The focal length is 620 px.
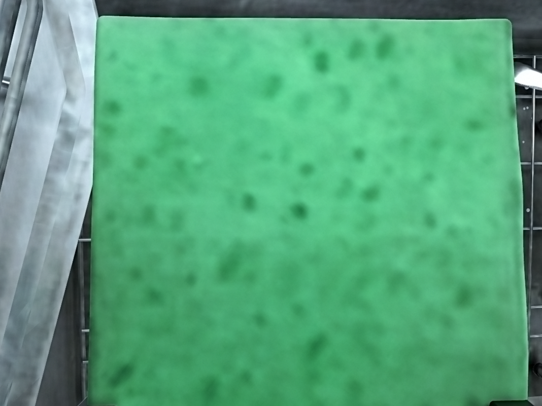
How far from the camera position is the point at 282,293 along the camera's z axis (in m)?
0.106

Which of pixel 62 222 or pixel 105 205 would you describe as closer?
pixel 105 205

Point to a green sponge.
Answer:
[328, 313]

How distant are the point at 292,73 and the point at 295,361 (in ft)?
0.167

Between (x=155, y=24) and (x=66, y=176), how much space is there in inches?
7.30

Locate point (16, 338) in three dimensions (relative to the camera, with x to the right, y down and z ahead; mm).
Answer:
(-116, 62, 281)

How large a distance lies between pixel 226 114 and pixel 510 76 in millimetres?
52

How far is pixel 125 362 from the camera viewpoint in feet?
0.341

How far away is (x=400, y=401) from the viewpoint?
104mm

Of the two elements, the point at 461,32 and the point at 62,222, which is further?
the point at 62,222

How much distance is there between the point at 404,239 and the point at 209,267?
3.4 centimetres

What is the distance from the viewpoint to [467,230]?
0.108 meters

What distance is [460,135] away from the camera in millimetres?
110

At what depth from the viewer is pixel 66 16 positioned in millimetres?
274

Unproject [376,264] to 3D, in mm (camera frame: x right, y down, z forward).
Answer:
(18, 11, 107)

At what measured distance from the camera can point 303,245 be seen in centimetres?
10.7

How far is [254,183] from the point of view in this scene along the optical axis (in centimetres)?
10.8
